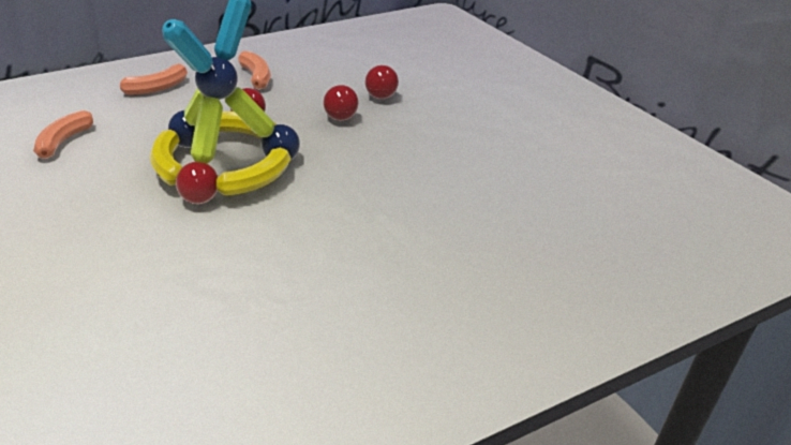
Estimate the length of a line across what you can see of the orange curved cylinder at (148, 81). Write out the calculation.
Actual size: about 7.5 cm
Endpoints: (120, 89), (187, 72)
Apparent size = sqrt((187 - 120)^2 + (89 - 72)^2) = 69 px
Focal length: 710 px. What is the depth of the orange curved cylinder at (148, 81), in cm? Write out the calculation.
Depth = focal length * actual size / apparent size = 710 * 7.5 / 69 = 77.2 cm
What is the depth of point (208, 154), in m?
0.58
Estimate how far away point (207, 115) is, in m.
0.58
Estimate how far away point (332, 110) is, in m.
0.69
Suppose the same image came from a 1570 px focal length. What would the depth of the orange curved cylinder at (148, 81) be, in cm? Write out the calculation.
Depth = focal length * actual size / apparent size = 1570 * 7.5 / 69 = 170.7 cm
